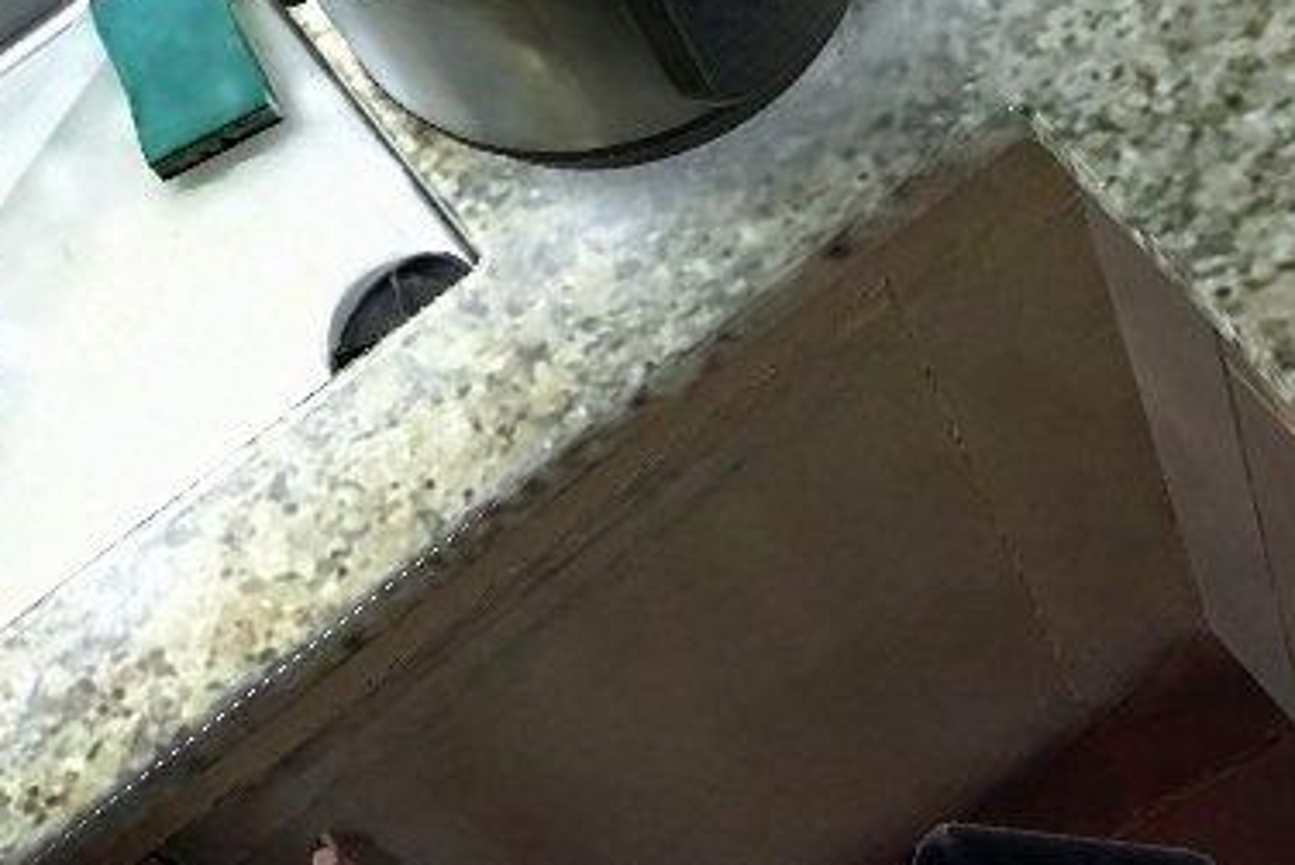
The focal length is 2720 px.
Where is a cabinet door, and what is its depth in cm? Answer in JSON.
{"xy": [514, 828], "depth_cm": 134.8}
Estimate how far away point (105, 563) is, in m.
1.09
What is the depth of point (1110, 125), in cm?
110.1
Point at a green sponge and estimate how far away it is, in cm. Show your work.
Location: (184, 8)
Edge pixels: (124, 89), (247, 35)
Size in pixels = √((247 − 124)² + (89 − 35)²) = 134 px
Actual size ≈ 6.7 cm
Distance from the camera = focal length × actual size / size in pixels = 2720 × 6.7 / 134 = 136.0 cm
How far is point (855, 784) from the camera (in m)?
1.59
